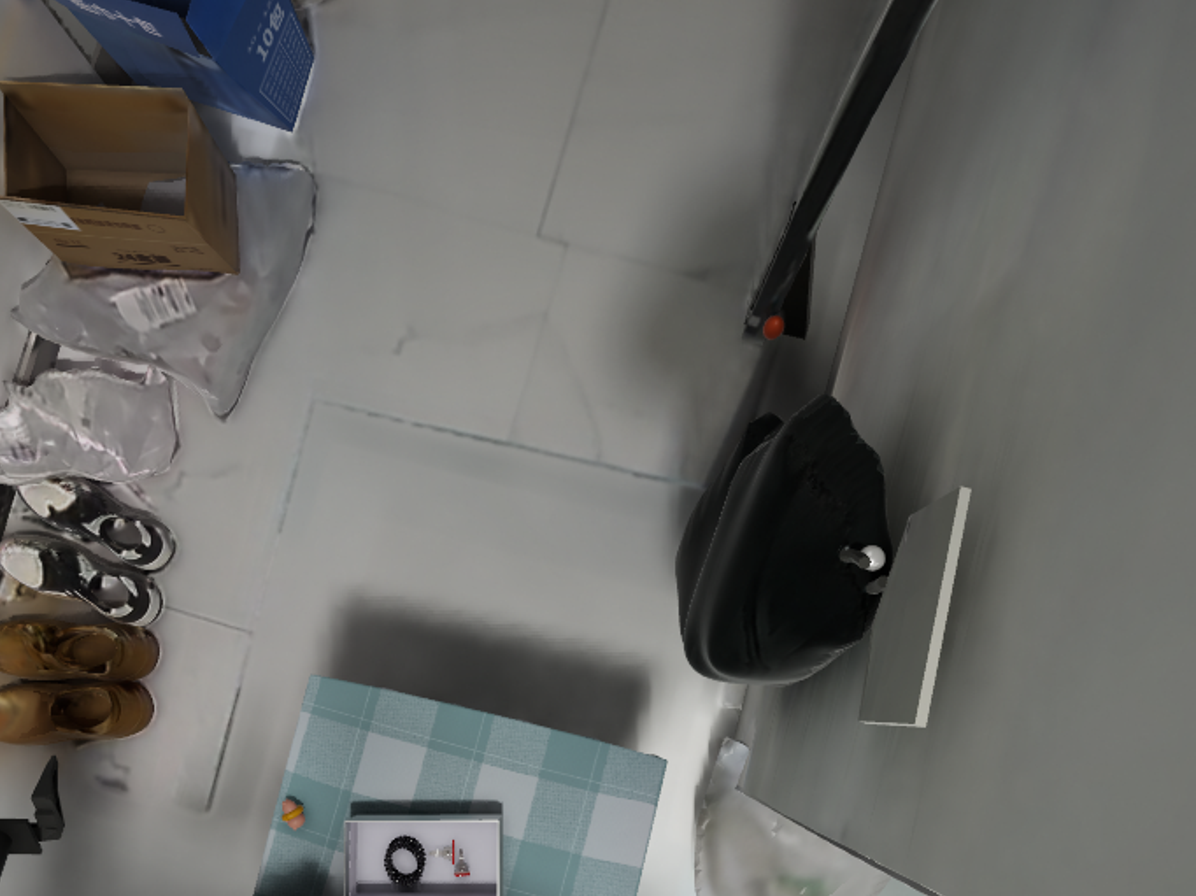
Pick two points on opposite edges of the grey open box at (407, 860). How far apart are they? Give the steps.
Real span ≈ 19.3 cm
Edge pixels: (344, 860), (502, 860)
Span in pixels = 502 − 344 = 158 px
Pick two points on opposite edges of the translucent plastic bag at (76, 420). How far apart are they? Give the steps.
Real span ≈ 17.9 cm
Edge pixels: (75, 368), (78, 476)
Span in pixels = √((78 − 75)² + (476 − 368)²) = 108 px
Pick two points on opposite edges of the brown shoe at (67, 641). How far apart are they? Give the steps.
Real span ≈ 9.6 cm
Edge pixels: (67, 678), (68, 622)
Span in pixels = √((68 − 67)² + (678 − 622)²) = 56 px
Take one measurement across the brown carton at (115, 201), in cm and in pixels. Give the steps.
Real span ≈ 28.7 cm
Edge pixels: (113, 267), (121, 86)
Span in pixels = √((121 − 113)² + (267 − 86)²) = 181 px
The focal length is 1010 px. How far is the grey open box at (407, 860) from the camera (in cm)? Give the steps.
Depth = focal length × real span ÷ span in pixels = 1010 × 19.3 ÷ 158 = 123.4 cm
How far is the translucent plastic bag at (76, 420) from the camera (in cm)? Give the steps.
Depth = focal length × real span ÷ span in pixels = 1010 × 17.9 ÷ 108 = 167.4 cm
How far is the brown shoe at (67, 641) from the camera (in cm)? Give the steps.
Depth = focal length × real span ÷ span in pixels = 1010 × 9.6 ÷ 56 = 173.1 cm
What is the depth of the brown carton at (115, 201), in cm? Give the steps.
Depth = focal length × real span ÷ span in pixels = 1010 × 28.7 ÷ 181 = 160.1 cm
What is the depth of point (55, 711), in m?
1.673
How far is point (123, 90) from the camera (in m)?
1.467
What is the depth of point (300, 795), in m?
1.283
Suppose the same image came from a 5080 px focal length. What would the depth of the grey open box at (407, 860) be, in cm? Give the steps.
Depth = focal length × real span ÷ span in pixels = 5080 × 19.3 ÷ 158 = 620.5 cm
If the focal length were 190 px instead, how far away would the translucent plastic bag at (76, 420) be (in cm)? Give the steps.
Depth = focal length × real span ÷ span in pixels = 190 × 17.9 ÷ 108 = 31.5 cm
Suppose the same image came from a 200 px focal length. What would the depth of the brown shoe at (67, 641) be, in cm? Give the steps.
Depth = focal length × real span ÷ span in pixels = 200 × 9.6 ÷ 56 = 34.3 cm
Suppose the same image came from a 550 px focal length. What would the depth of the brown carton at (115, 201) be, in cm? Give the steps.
Depth = focal length × real span ÷ span in pixels = 550 × 28.7 ÷ 181 = 87.2 cm
